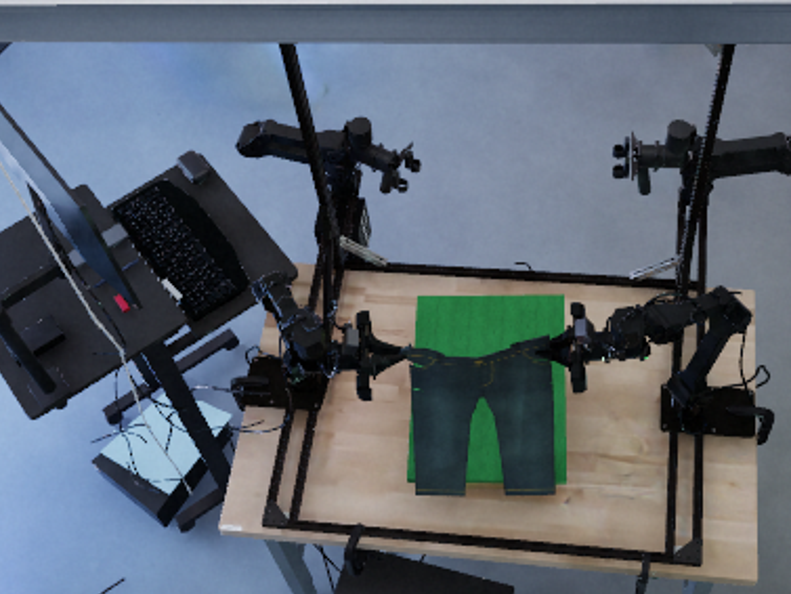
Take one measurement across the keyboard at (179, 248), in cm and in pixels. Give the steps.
Real span ≈ 19.7 cm
Edges: (153, 267), (213, 224)
Span in the image = √((213 - 153)² + (267 - 224)²) = 74 px
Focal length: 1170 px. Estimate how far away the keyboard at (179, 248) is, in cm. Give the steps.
Distance = focal length · real span / span in the image = 1170 · 19.7 / 74 = 311.5 cm
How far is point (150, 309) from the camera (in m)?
2.874
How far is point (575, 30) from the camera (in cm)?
82.4
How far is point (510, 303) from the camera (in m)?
2.845
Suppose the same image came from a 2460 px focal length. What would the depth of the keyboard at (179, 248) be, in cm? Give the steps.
Distance = focal length · real span / span in the image = 2460 · 19.7 / 74 = 654.9 cm
